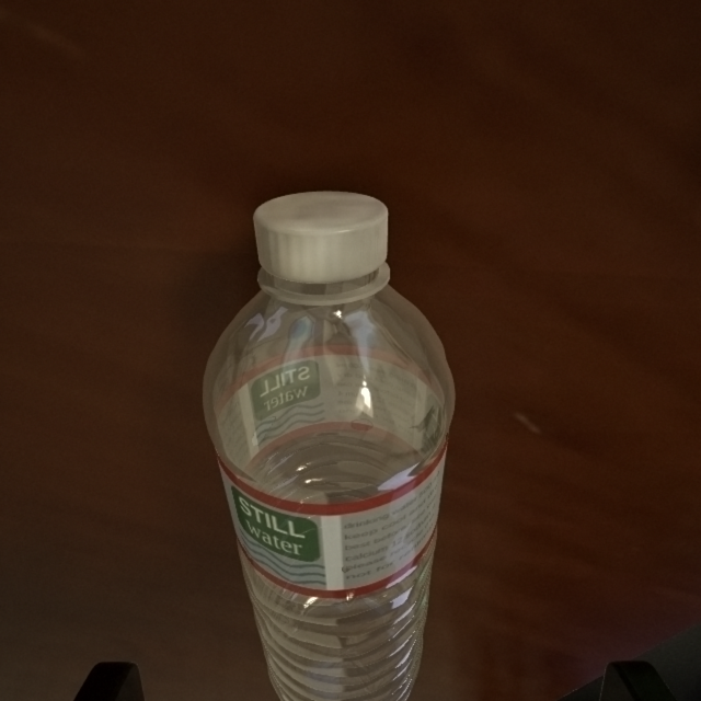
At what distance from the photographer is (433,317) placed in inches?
5.86

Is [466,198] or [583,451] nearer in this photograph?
[466,198]

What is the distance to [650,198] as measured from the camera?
0.425ft

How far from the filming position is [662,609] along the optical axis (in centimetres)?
25.0

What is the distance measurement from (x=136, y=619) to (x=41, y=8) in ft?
0.863

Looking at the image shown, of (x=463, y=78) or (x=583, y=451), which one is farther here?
(x=583, y=451)

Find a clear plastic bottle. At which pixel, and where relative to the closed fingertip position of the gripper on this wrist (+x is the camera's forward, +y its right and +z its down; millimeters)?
[359, 505], offset (1, -2, -29)

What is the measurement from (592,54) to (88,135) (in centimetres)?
12.5

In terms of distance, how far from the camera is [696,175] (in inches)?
4.97

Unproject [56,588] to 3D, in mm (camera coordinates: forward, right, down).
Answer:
(228, -144, 117)

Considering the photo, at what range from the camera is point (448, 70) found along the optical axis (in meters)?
0.112

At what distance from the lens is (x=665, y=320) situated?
15.1 centimetres

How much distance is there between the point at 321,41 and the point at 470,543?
0.203 metres

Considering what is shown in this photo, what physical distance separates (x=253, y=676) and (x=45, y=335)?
9.69 inches

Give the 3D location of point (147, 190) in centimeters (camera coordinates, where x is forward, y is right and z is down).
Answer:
(12.6, -5.5, -4.3)

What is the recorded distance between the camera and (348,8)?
4.12 inches

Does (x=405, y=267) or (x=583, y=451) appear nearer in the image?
(x=405, y=267)

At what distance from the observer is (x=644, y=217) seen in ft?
0.434
